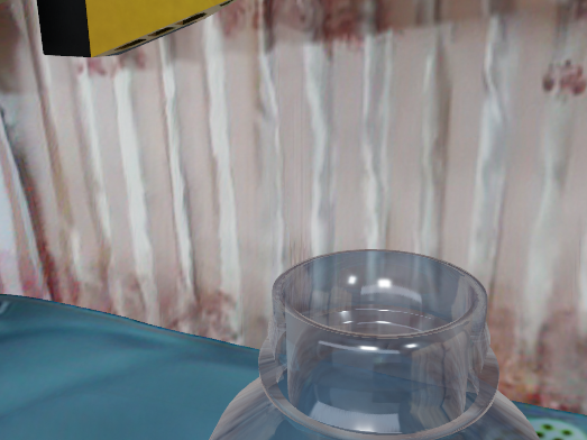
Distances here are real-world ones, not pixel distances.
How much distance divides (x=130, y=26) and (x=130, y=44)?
1.7 centimetres

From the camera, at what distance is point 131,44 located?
0.665 ft

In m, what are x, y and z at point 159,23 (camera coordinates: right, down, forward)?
(-0.043, -0.064, 0.185)

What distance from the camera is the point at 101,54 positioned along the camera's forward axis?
194 mm

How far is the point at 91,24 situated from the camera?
0.617 ft

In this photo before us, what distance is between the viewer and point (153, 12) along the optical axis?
0.184 meters

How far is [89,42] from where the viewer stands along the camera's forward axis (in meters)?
0.190

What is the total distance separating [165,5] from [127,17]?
1.4 centimetres

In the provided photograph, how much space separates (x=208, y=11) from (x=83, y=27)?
0.041 m

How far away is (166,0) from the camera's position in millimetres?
183

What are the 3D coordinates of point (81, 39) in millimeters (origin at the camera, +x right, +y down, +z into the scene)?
(-70, -59, 190)

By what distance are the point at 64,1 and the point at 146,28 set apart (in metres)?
0.028

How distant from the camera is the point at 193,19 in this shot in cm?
19.8

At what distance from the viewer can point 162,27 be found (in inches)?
7.30

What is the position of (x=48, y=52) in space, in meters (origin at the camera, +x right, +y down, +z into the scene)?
(-0.082, -0.056, 0.192)

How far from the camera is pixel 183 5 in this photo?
0.182 metres
